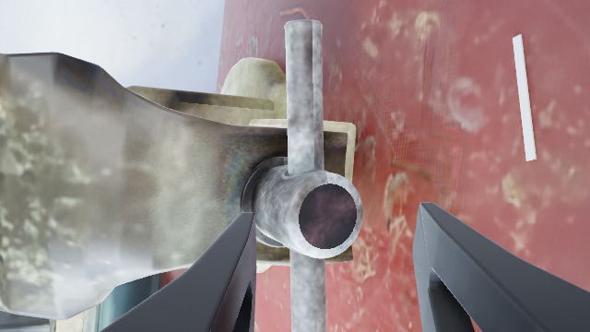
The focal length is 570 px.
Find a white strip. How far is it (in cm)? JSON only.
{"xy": [519, 52], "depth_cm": 18.6}
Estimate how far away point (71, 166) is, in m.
0.198
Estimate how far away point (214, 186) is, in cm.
20.4
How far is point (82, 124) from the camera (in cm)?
19.8
